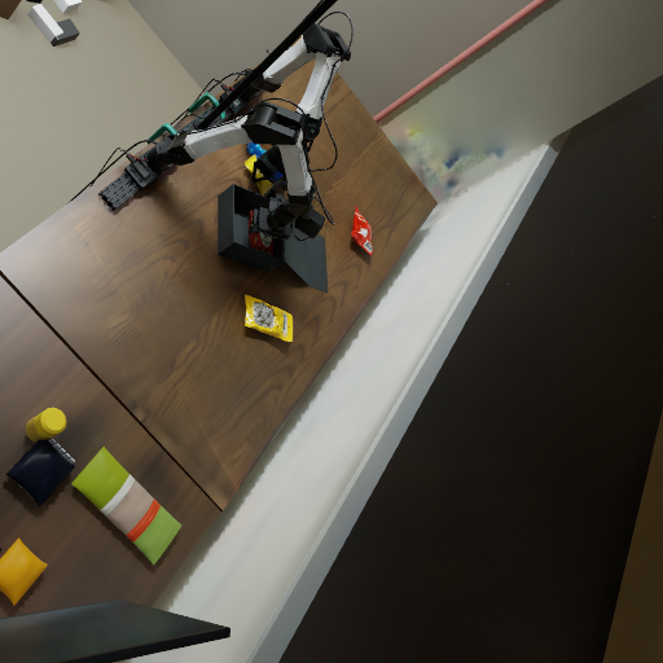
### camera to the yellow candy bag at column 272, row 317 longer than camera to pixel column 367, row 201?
No

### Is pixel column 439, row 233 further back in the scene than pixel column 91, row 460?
Yes

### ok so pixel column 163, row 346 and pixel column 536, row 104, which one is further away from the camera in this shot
Pixel column 536, row 104

